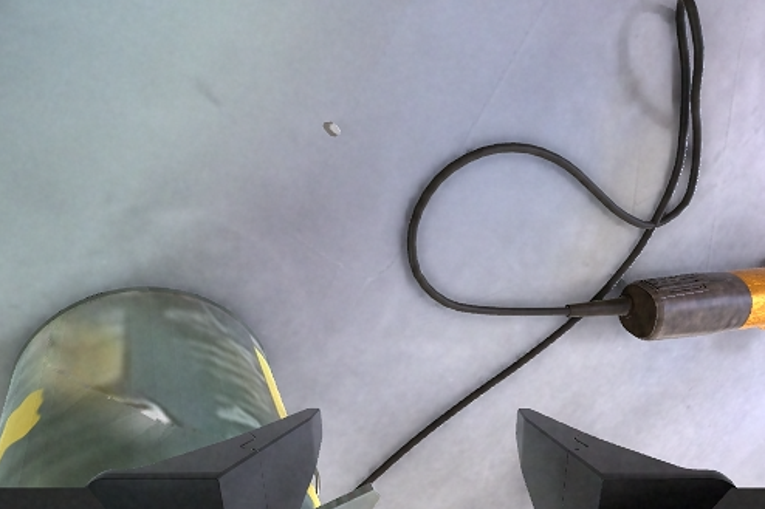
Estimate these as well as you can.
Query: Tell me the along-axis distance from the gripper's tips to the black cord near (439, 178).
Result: 0.274 metres
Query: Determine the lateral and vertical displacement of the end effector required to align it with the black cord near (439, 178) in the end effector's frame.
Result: 0.008 metres to the right, 0.025 metres up
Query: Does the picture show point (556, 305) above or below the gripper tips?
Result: above
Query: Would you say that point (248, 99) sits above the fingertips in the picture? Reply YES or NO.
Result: YES
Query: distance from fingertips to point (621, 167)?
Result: 0.376 metres
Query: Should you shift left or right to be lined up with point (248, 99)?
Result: left
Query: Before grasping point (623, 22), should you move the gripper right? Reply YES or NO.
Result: YES
